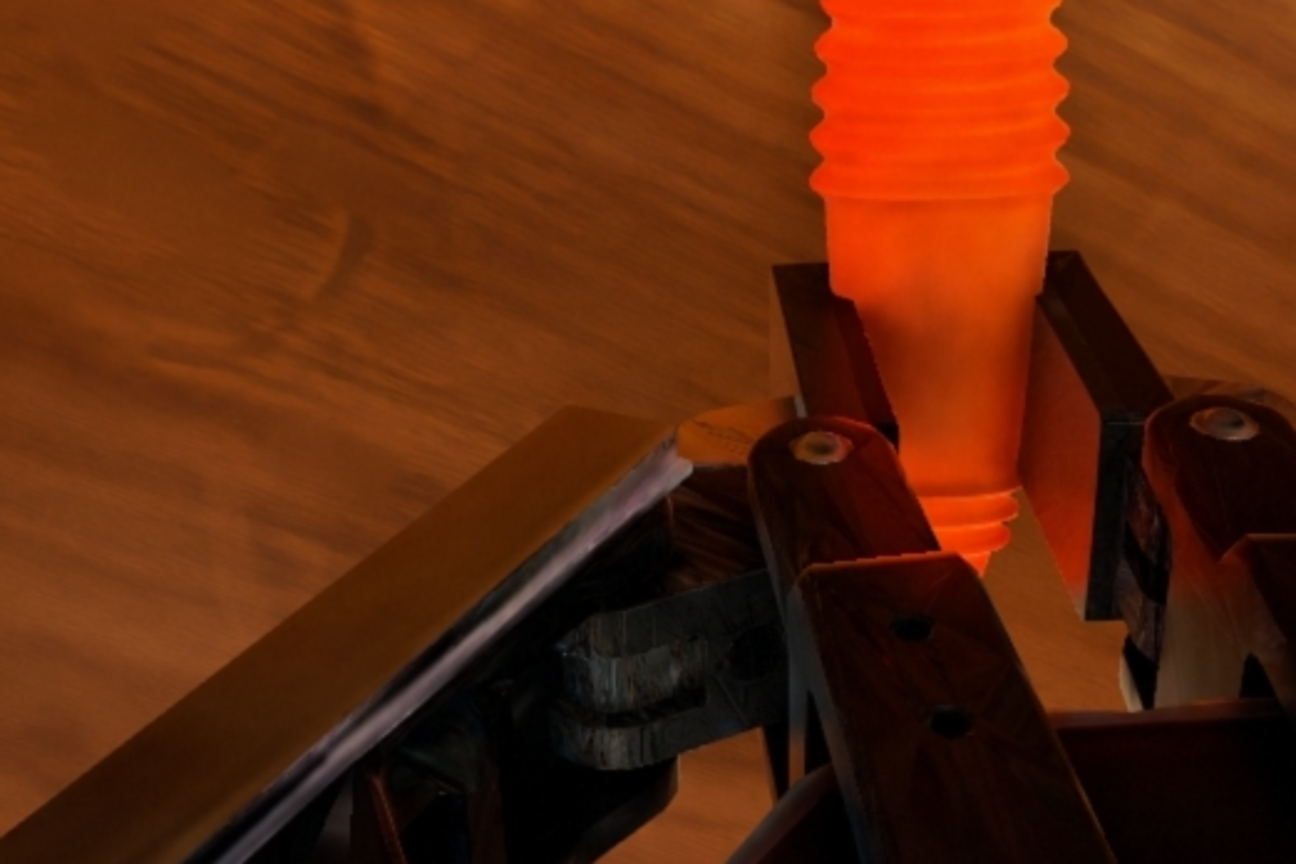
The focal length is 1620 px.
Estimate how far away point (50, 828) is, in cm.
8.5
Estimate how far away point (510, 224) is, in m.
0.200
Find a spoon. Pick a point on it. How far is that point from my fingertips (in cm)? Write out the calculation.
Where the fingertips would meet: at (918, 343), depth ≈ 17.3 cm
Spoon: at (979, 55), depth ≈ 14.5 cm
Ahead = object depth − fingertip depth = 14.5 − 17.3 = -2.8 cm
Right of the fingertips ≈ 0.2 cm
Down from the fingertips ≈ -2.5 cm
Straight-line distance = √(ahead² + right² + down²) = √((-2.8)² + 0.2² + (-2.5)²) = 3.8 cm
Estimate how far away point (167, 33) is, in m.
0.187
